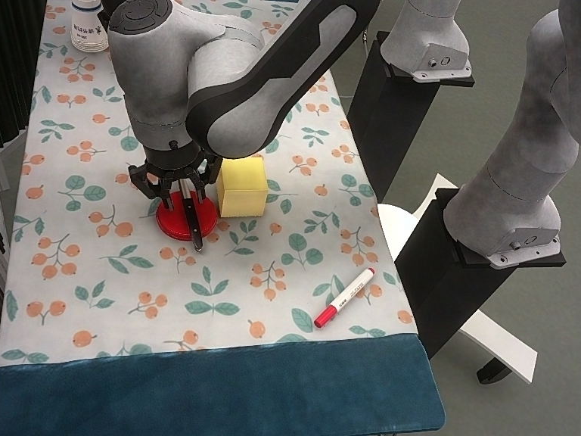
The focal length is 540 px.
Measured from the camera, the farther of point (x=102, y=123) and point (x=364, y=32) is point (x=364, y=32).
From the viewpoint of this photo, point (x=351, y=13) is 0.508 metres away.
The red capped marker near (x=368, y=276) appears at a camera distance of 0.862 metres.
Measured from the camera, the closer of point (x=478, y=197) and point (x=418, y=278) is point (x=478, y=197).
